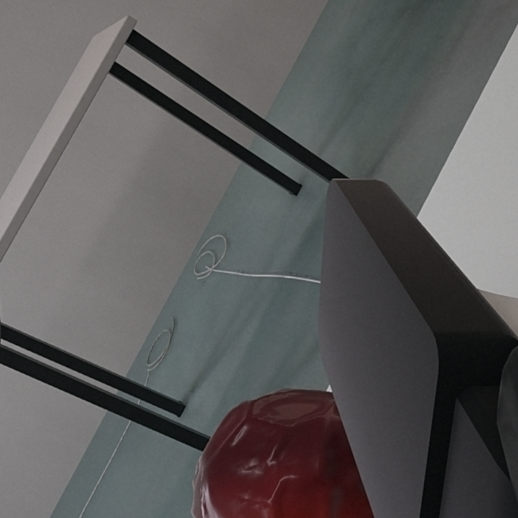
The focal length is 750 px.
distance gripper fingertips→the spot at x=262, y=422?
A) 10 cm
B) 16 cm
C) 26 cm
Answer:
B
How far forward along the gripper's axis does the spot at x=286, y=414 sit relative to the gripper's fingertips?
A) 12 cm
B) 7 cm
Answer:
A
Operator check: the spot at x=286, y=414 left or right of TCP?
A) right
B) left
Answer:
A
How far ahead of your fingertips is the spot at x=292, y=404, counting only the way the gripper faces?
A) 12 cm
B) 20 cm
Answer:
A
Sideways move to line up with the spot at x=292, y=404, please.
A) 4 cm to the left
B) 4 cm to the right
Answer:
B
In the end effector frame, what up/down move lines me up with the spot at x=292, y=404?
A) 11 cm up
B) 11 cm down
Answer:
B
